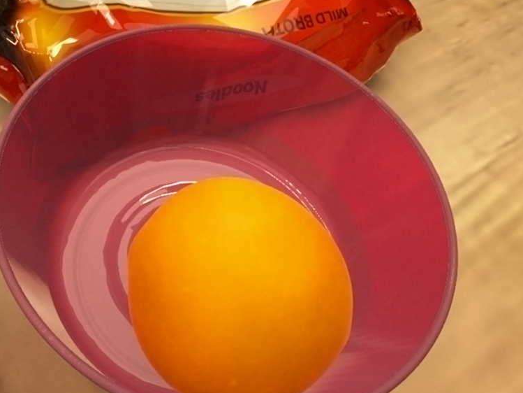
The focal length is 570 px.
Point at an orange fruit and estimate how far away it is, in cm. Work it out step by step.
Position in the image: (223, 309)
Opposite edges: (154, 213), (319, 379)
Size in the image = √((319 - 154)² + (379 - 213)²) = 234 px
Real size ≈ 5.3 cm
Distance from the camera = focal length × real size / size in the image = 570 × 5.3 / 234 = 12.9 cm
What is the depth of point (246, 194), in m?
0.132
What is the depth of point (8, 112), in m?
0.206
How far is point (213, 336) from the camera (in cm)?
11.8
